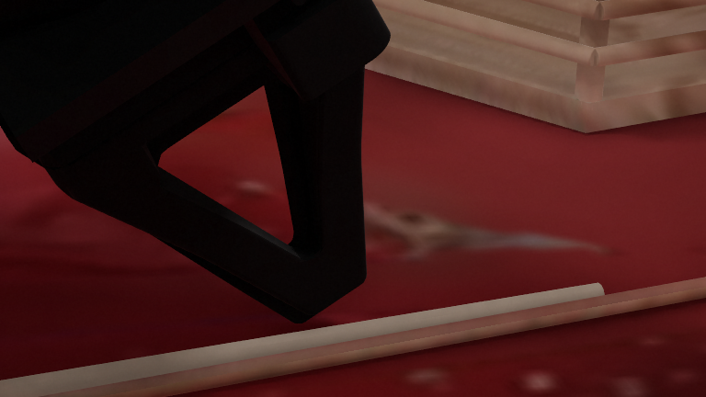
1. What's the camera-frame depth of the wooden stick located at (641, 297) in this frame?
57.0 cm
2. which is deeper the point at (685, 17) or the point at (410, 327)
The point at (685, 17)
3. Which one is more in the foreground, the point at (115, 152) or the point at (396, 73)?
The point at (115, 152)
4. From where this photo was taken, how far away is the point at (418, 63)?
66.7 cm
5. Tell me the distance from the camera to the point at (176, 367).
53.6 cm
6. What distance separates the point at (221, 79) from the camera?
49.3 cm
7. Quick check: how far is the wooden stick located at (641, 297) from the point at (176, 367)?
10.3 cm
